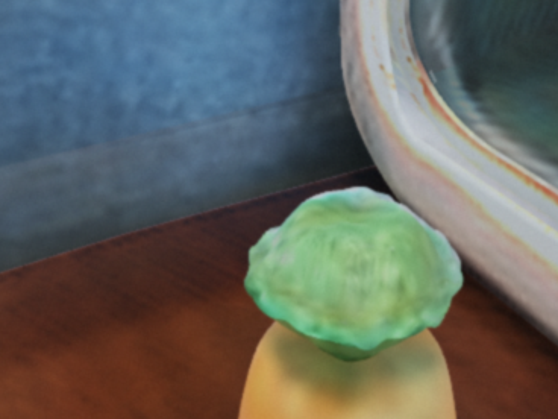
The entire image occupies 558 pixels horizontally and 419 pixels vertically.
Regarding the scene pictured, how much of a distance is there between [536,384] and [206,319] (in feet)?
0.233

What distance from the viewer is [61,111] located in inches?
11.00

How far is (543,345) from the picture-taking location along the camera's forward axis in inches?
8.33

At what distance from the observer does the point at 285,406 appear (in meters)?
0.158

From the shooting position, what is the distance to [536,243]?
20.3cm

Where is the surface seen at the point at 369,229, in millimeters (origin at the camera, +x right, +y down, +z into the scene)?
(13, 3, 146)

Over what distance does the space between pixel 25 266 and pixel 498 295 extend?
0.360ft

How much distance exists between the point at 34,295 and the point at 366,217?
0.342 feet

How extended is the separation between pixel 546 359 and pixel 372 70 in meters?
0.076

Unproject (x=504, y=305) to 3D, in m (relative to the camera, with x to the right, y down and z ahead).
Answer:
(0.050, 0.021, 0.222)

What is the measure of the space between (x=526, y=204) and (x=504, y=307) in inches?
1.02

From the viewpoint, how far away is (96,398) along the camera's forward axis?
20.0cm

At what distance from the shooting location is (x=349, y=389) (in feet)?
0.510

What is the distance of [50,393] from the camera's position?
0.201m

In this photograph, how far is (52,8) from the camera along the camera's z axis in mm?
268

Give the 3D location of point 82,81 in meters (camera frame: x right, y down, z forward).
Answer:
(-0.055, -0.036, 0.279)

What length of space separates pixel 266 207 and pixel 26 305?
0.216 feet

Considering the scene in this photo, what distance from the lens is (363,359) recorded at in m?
0.158
